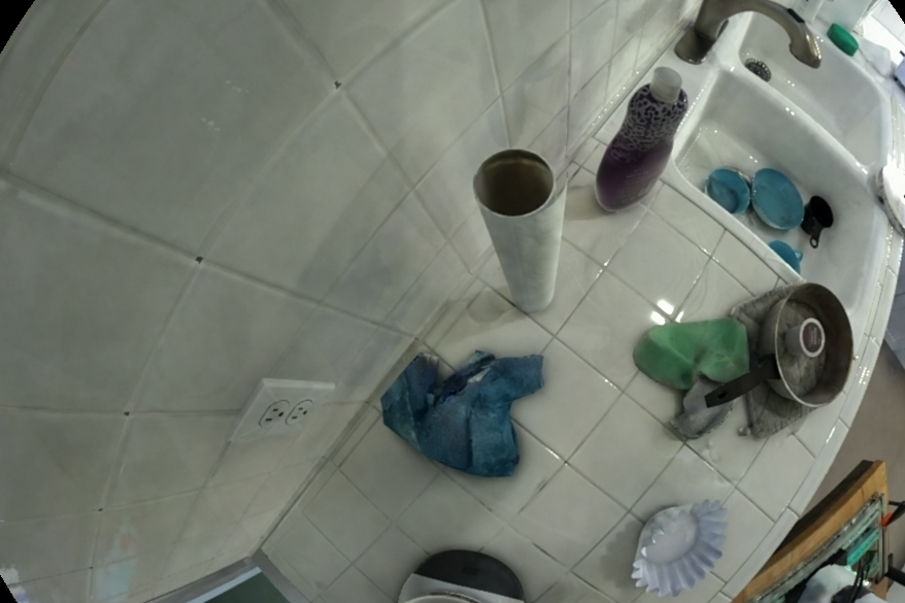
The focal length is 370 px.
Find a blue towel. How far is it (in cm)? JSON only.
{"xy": [487, 432], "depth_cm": 40.0}
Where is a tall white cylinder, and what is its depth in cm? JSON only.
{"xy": [524, 228], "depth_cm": 19.6}
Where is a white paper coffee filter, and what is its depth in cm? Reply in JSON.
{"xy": [658, 551], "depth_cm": 36.1}
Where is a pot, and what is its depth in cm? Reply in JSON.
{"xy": [828, 392], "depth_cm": 30.1}
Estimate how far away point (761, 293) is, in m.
0.389
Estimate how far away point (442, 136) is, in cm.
24.6
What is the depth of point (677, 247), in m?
0.427
